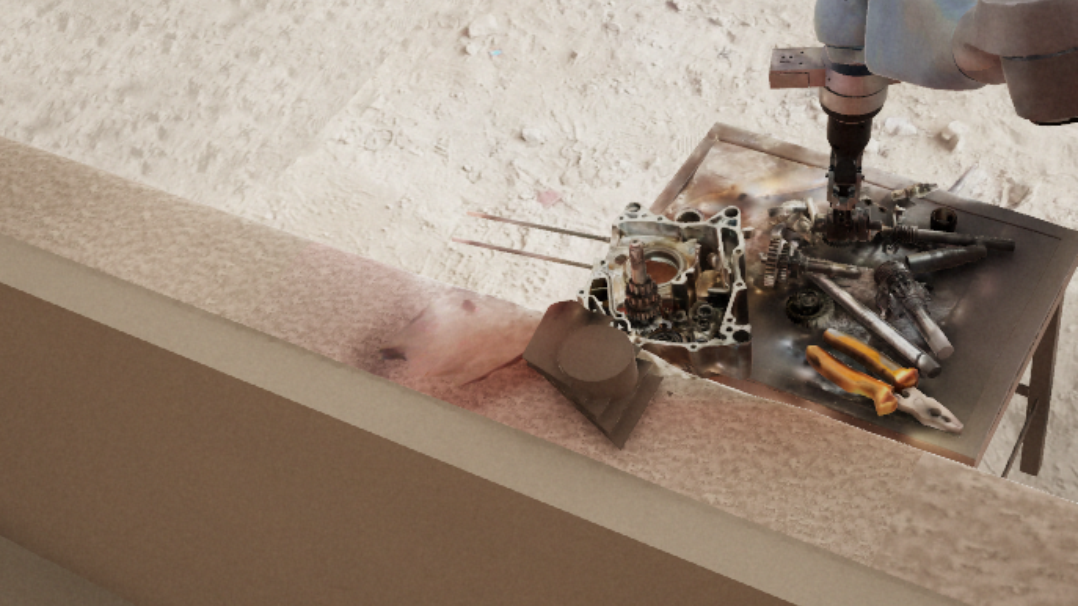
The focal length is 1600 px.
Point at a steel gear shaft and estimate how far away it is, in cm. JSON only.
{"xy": [791, 264], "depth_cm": 190.6}
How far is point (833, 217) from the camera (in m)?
1.85
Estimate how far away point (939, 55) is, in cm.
146.1
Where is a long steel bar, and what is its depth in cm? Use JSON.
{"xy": [870, 321], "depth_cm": 185.9}
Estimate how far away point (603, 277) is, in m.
1.91
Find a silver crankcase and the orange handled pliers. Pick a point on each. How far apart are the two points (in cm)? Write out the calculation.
Silver crankcase: at (703, 335), depth ≈ 188.7 cm
Orange handled pliers: at (849, 383), depth ≈ 179.8 cm
Gap in the image plane ≈ 16.0 cm
Depth gap = 188.7 − 179.8 = 8.9 cm
Total distance = √(gap in the image plane² + depth gap²) = √(16.0² + 8.9²) = 18.3 cm
